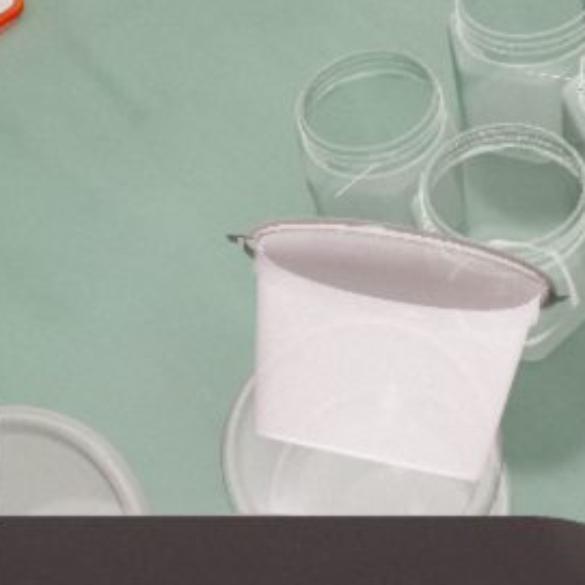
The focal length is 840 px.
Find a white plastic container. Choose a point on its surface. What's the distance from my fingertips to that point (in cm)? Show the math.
Where the fingertips would meet: pixel (303, 455), depth: about 10.5 cm
White plastic container: pixel (406, 350), depth: about 16.4 cm
Ahead = object depth - fingertip depth = 16.4 - 10.5 = 5.9 cm
Right of the fingertips: about 2.3 cm
Down from the fingertips: about -0.3 cm
Distance = sqrt(ahead^2 + right^2 + down^2) = sqrt(5.9^2 + 2.3^2 + (-0.3)^2) = 6.3 cm
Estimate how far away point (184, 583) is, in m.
0.02
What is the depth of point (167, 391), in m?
0.33
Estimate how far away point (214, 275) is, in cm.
36.1
